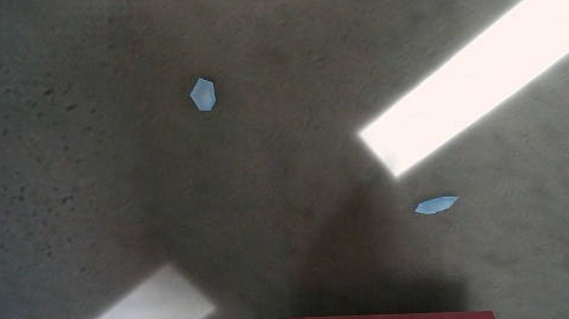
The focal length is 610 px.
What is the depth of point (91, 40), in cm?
15.7
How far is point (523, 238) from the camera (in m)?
0.18
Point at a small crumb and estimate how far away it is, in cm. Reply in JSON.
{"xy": [206, 102], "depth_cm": 16.0}
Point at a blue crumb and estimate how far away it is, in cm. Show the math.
Pixel: (436, 207)
Endpoints: (414, 211), (456, 199)
Apparent size = √((456 − 414)² + (211 − 199)²) = 44 px
Real size ≈ 1.2 cm
Distance = focal length × real size / apparent size = 610 × 1.2 / 44 = 16.6 cm
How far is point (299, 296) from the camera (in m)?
0.18
